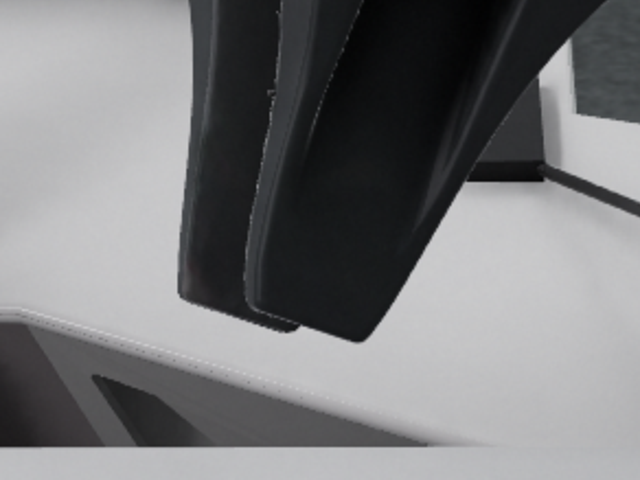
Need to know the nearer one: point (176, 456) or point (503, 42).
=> Point (503, 42).
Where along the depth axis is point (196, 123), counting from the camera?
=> 59.8 cm.
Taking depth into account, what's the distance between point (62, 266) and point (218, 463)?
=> 13.2 cm.
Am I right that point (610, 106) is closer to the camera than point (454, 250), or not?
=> No.
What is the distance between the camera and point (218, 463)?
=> 90.8 cm.
